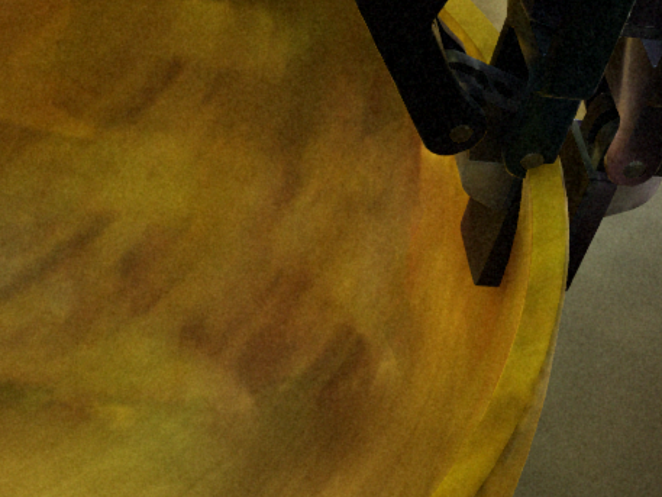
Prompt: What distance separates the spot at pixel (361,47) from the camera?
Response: Approx. 43.7 cm

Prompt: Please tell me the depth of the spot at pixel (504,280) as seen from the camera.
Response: Approx. 38.4 cm

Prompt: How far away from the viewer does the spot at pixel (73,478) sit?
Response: Approx. 47.0 cm

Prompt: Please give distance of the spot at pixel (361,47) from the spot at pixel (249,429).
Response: Approx. 11.4 cm

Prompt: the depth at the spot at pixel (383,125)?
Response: Approx. 44.0 cm

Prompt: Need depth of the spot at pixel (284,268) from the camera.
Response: Approx. 47.3 cm

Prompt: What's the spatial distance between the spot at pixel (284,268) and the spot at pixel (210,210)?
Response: Approx. 3.1 cm

